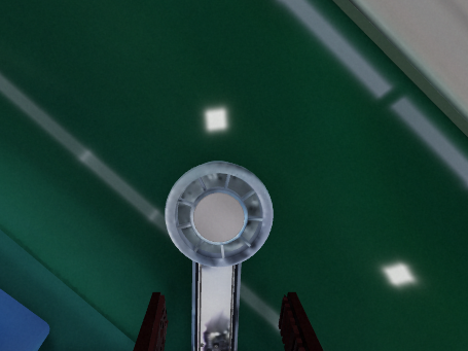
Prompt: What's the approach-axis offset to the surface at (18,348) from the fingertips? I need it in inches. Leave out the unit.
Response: 0.4

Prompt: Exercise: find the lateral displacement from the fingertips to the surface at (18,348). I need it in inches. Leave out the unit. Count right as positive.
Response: -4.9

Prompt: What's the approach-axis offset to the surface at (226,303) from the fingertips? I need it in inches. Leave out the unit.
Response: 1.0

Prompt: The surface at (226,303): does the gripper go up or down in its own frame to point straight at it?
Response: down

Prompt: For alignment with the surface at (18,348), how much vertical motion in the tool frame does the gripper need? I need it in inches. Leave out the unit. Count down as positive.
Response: 1.7

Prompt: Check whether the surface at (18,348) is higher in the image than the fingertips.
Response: no

